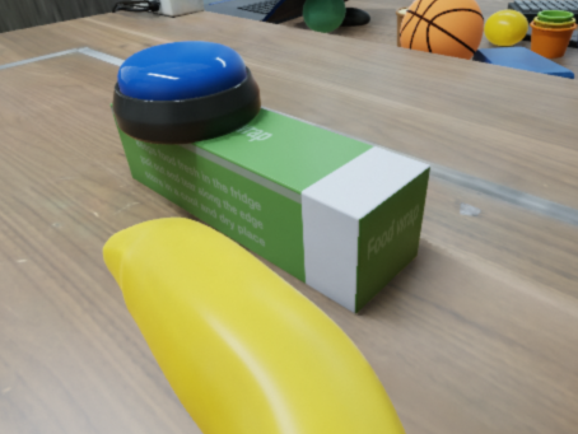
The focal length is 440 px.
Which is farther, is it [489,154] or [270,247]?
[489,154]

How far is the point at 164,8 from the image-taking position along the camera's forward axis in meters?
0.814

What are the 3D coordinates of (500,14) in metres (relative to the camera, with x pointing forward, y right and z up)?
(0.708, 0.343, 0.327)

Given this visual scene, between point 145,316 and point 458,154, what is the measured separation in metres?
0.294

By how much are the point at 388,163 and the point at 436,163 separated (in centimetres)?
13.3

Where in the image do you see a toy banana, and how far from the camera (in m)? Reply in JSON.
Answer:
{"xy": [284, 409], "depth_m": 0.080}

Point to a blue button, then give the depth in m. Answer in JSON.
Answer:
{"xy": [157, 97], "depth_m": 0.240}

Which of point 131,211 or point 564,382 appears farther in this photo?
point 131,211

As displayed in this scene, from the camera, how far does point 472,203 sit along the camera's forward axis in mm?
289

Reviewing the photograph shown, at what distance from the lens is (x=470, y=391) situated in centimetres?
17.9

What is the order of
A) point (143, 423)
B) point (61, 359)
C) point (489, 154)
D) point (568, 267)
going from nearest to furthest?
point (143, 423)
point (61, 359)
point (568, 267)
point (489, 154)

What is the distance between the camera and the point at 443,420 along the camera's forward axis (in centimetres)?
17.0

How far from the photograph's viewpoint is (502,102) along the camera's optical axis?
42.3 cm

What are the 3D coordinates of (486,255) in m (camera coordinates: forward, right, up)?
(0.246, 0.112, -0.022)

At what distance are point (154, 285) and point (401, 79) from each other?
443mm

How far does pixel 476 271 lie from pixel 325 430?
186mm

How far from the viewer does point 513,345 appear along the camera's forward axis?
0.643 ft

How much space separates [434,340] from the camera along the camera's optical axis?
201mm

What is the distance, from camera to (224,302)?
9.9 centimetres
